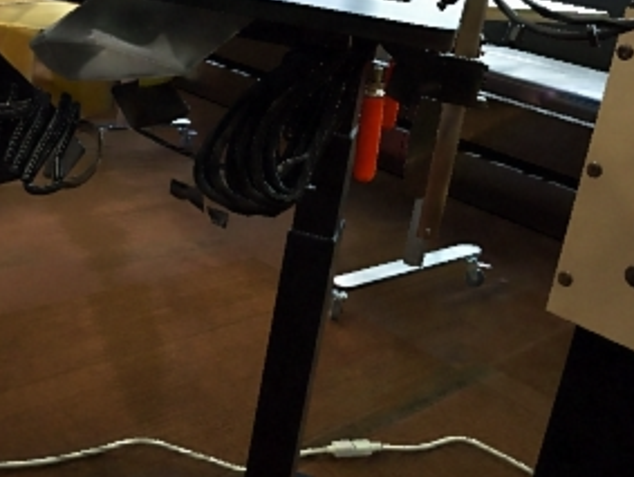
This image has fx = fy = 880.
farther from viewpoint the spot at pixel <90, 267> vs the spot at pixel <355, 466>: The spot at pixel <90, 267>.
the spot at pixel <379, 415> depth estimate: 6 ft.
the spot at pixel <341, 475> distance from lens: 5 ft.
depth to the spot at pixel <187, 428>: 5 ft.
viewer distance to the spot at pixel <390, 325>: 7 ft.
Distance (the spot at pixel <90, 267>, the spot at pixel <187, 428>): 2 ft.
